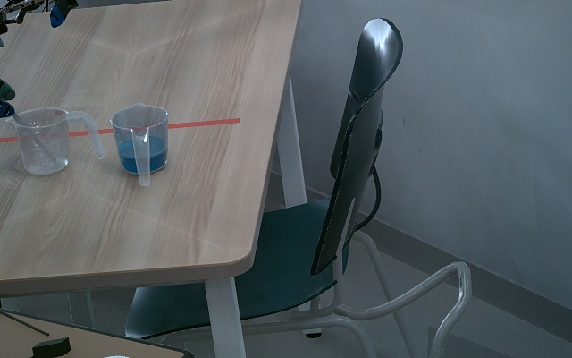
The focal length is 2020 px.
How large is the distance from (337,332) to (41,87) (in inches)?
36.45

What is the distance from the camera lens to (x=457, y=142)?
418.1 cm

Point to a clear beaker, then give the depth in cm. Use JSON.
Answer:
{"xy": [141, 125], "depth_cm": 328.0}

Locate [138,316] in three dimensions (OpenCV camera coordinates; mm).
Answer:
(-260, 241, 3552)

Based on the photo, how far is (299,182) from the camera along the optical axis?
13.344ft

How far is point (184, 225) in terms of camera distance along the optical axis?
304.1cm

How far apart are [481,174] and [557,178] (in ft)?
0.795

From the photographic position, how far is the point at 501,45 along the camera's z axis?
3.946 metres

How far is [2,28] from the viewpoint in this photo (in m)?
3.382

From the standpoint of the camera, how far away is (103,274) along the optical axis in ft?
9.607

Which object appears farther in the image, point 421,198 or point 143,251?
point 421,198

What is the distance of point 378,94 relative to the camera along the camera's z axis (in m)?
3.311

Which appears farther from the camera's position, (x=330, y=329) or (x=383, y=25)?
(x=330, y=329)

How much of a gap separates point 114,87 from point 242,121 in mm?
330

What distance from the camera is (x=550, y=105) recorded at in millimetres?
3881

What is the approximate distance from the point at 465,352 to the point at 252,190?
1.093m

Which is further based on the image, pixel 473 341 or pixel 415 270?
pixel 415 270

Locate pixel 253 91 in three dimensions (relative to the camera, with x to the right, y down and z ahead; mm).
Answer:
(-57, -152, 3514)
